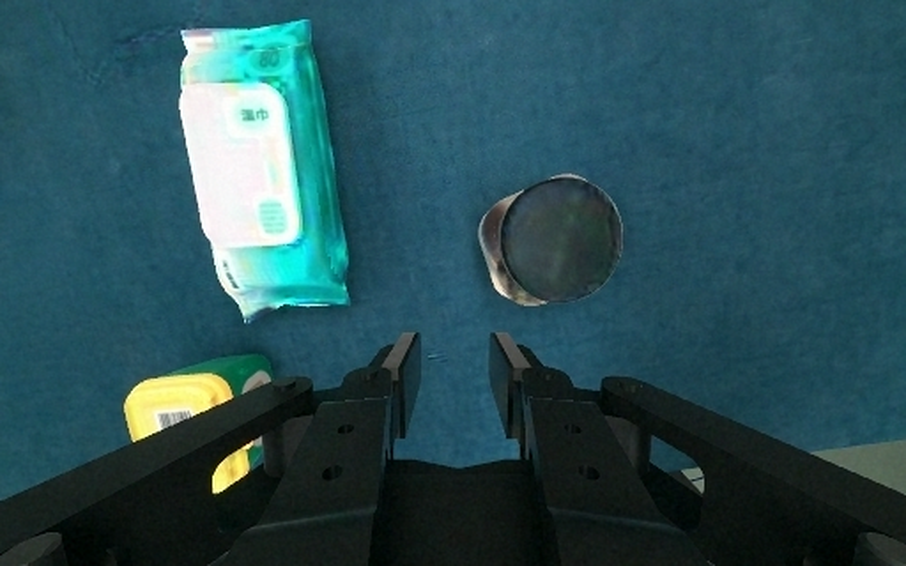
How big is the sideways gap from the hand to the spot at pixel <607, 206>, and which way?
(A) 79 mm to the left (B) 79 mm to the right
(B)
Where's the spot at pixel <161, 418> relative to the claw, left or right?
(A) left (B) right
(A)
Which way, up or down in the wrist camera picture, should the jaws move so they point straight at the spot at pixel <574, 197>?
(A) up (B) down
(A)
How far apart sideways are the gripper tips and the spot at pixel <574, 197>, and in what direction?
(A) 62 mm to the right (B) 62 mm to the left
(A)
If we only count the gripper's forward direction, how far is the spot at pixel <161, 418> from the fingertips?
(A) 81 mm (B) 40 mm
(A)
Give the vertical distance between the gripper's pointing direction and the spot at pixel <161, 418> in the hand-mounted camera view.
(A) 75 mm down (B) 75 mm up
(A)
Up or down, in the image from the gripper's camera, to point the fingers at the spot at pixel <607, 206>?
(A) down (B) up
(B)
